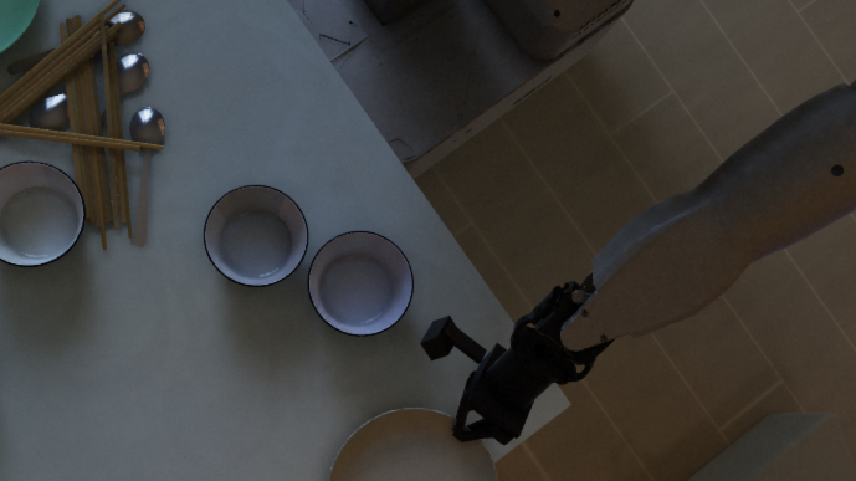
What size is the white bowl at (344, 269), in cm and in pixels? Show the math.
True span ≈ 11.7 cm
Edge pixels: (323, 246), (398, 321)
Span in pixels = √((398 − 323)² + (321 − 246)²) = 106 px
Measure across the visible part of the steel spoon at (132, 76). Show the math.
True span ≈ 4.5 cm
Edge pixels: (132, 52), (132, 90)
Span in pixels = 90 − 52 = 38 px
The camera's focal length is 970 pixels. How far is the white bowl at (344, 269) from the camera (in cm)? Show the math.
Depth = focal length × true span ÷ span in pixels = 970 × 11.7 ÷ 106 = 107.1 cm
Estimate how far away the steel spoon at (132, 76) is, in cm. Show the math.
Depth = focal length × true span ÷ span in pixels = 970 × 4.5 ÷ 38 = 114.9 cm
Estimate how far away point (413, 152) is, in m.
1.400
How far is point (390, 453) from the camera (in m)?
1.090
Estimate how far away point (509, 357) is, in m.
0.985
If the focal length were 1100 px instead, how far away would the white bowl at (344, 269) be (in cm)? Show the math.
Depth = focal length × true span ÷ span in pixels = 1100 × 11.7 ÷ 106 = 121.4 cm
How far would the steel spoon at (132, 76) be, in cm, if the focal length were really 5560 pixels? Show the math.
Depth = focal length × true span ÷ span in pixels = 5560 × 4.5 ÷ 38 = 658.4 cm
